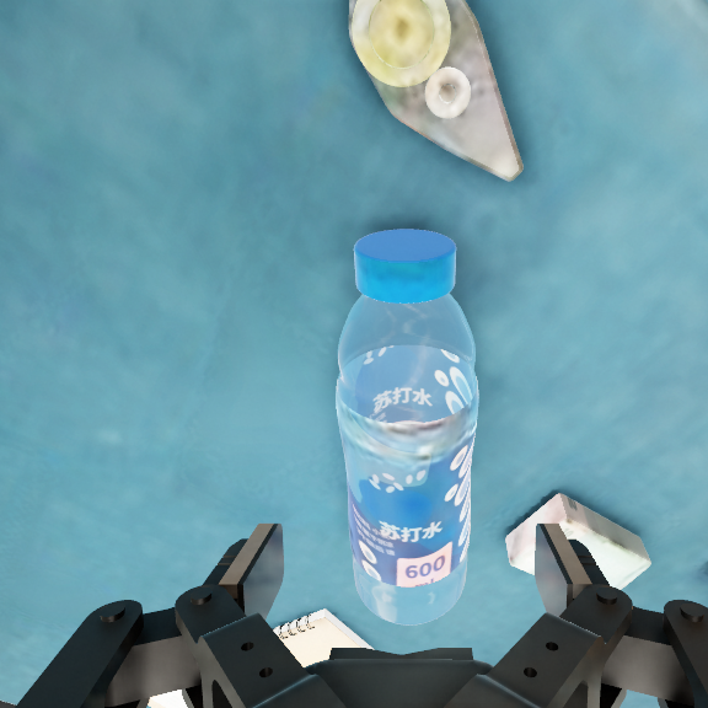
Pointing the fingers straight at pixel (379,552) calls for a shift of 2 cm to the left and 5 cm down.
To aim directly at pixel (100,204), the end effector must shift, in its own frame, up.
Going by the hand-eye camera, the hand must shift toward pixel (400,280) up.
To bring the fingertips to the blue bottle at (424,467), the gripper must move 1 cm to the right, 1 cm up and 5 cm forward.
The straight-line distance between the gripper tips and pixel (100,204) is 20 cm.
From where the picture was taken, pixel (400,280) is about 19 cm away.
